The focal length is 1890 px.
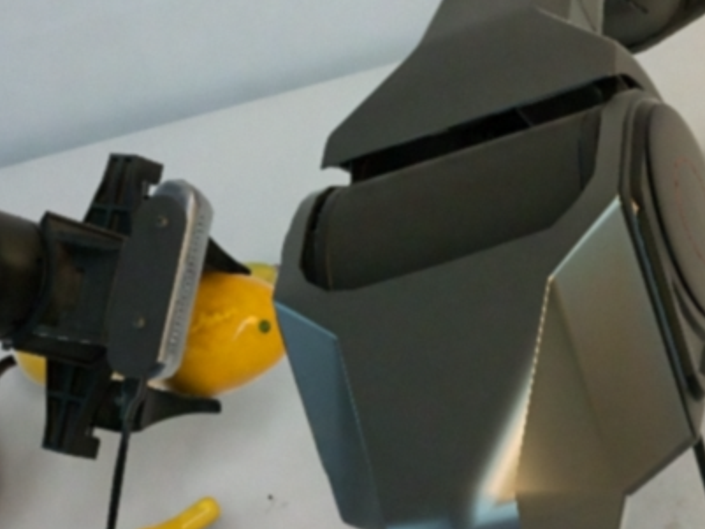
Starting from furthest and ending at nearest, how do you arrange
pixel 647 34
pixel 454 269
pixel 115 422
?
pixel 115 422 > pixel 647 34 > pixel 454 269

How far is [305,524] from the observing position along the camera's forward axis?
947 millimetres

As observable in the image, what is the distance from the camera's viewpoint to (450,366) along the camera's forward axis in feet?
1.33

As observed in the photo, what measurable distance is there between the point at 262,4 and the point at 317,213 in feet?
2.56

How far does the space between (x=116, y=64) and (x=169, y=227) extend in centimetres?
50.4

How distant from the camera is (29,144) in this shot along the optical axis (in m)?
1.38

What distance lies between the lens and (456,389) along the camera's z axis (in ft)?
1.32

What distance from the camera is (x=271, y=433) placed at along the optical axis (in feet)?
3.33

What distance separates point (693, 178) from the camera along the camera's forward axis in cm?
44.0

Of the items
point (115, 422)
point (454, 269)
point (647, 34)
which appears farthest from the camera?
point (115, 422)

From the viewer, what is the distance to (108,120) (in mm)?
1344

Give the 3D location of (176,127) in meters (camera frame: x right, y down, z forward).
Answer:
(-0.122, -0.095, 1.320)

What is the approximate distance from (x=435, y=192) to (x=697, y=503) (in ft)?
1.40

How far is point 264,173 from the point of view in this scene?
121.7 centimetres

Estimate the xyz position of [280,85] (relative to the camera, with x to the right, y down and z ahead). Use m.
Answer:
(-0.049, -0.121, 1.281)

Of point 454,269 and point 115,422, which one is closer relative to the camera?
point 454,269

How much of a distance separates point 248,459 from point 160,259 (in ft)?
0.71

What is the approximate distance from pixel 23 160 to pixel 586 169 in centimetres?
101.9

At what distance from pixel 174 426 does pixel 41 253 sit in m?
0.24

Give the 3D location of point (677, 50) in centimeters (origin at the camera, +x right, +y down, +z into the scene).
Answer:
(19.0, -12.5, 109.6)

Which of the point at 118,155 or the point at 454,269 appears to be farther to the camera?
the point at 118,155

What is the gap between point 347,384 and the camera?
419 mm
